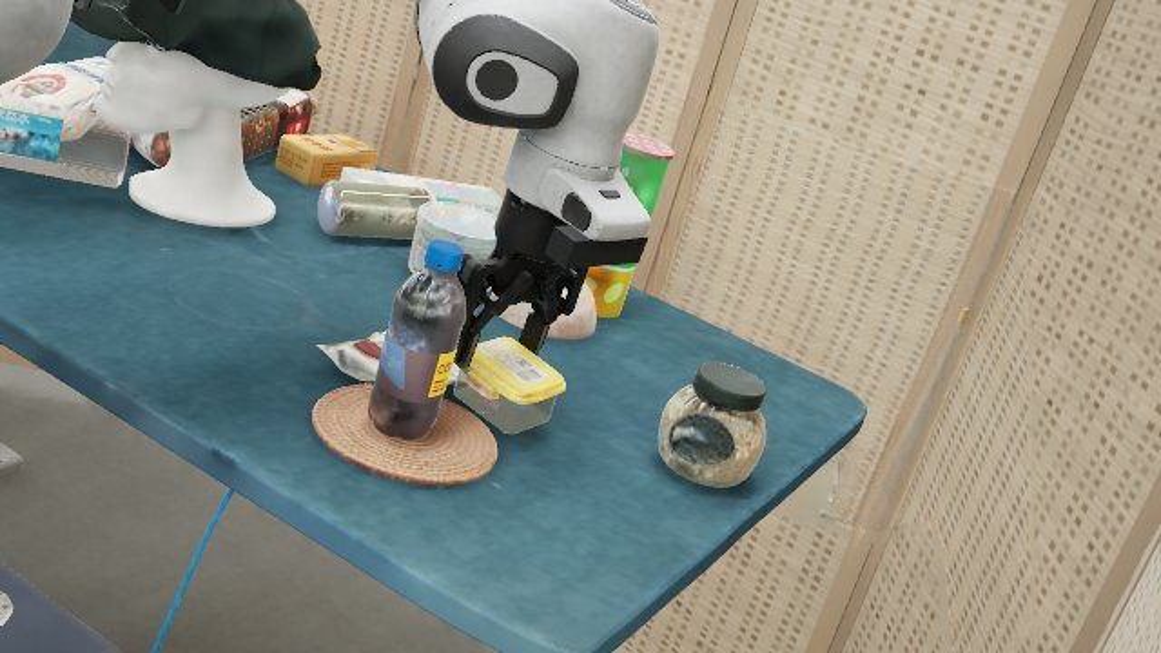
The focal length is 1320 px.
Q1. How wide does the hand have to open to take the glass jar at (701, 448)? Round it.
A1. 0.09 metres

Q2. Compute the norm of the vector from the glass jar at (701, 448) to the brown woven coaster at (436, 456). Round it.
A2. 0.24 metres

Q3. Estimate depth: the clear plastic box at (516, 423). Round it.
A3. 1.13 metres

